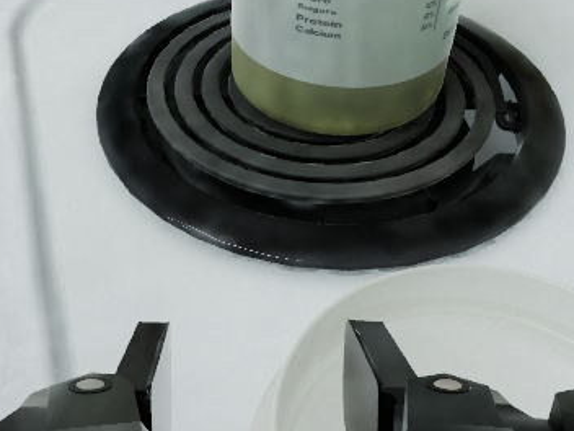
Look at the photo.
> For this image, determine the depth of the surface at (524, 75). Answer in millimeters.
342 mm.
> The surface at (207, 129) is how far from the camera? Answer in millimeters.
296 mm.
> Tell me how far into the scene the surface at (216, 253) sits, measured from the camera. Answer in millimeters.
271 mm.
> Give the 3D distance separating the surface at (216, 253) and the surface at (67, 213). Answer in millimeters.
58 mm.
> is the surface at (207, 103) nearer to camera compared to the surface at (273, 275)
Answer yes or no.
No.
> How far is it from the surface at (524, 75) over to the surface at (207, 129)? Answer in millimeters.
142 mm.
